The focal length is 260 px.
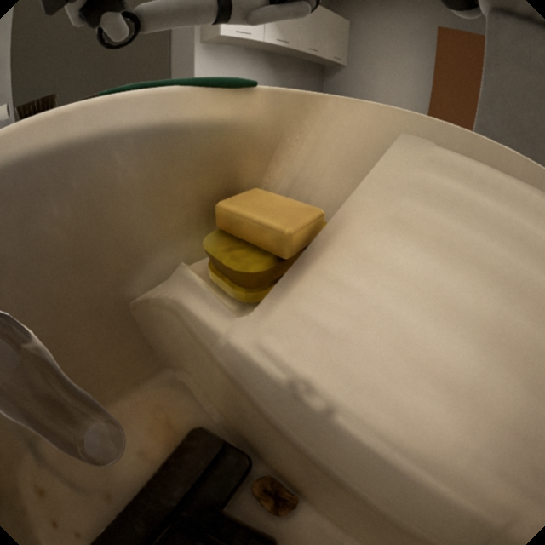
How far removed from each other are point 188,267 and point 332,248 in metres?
0.117

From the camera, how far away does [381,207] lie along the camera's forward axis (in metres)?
0.161

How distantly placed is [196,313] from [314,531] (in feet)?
0.688

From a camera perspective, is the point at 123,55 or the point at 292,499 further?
the point at 123,55

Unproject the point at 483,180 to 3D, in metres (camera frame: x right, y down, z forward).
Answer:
(0.158, -0.069, 0.138)

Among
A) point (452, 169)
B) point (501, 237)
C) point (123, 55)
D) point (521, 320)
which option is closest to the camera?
point (521, 320)

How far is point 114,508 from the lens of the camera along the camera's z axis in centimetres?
12.6

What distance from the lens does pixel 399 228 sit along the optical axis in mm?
149

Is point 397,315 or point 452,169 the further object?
point 452,169

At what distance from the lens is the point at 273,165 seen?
0.228 m

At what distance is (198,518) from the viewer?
0.119 meters

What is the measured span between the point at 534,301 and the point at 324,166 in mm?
203

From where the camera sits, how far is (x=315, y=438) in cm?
11.2

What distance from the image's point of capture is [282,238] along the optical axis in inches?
6.08

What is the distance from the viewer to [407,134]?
18.4 cm

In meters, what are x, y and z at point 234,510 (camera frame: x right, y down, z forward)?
(-0.032, 0.199, 0.147)

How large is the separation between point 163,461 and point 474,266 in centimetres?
28.7

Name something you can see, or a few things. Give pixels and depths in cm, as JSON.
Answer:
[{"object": "clear bottle", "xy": [72, 410], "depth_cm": 11.9}]
